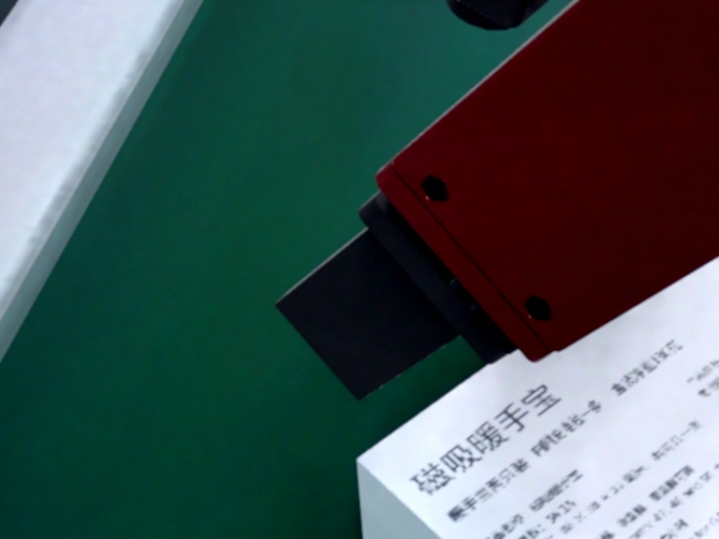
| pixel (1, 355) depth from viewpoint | 16.8 inches |
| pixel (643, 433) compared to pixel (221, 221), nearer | pixel (643, 433) |
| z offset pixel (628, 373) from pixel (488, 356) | 2.8 inches |
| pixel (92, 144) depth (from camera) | 18.5 inches |
